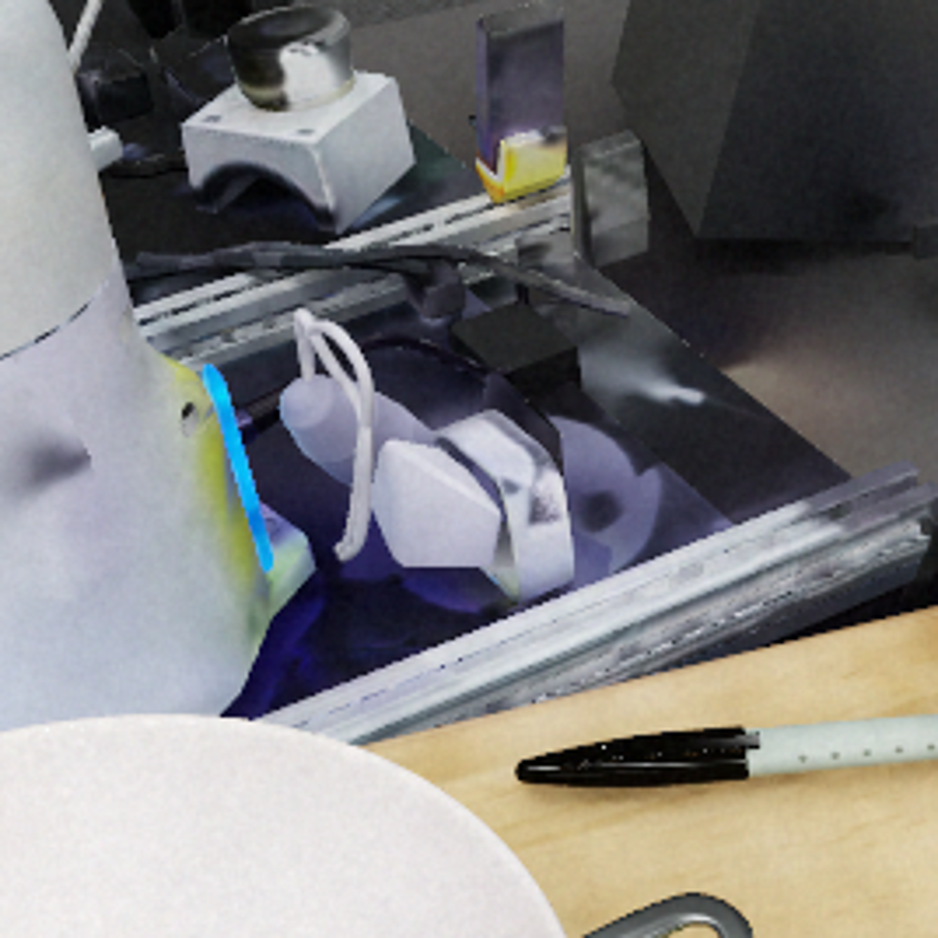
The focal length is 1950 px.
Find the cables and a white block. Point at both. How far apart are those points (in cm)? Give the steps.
Cables: pixel (320, 264), depth ≈ 79.3 cm
White block: pixel (320, 120), depth ≈ 89.3 cm
Difference across the image ≈ 7.7 cm
Depth difference = 89.3 - 79.3 = 10.0 cm
Straight-line distance = √(difference across the image² + depth difference²) = √(7.7² + 10.0²) = 12.6 cm
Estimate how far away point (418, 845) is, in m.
0.329
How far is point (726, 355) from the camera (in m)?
2.352
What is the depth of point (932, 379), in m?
2.282
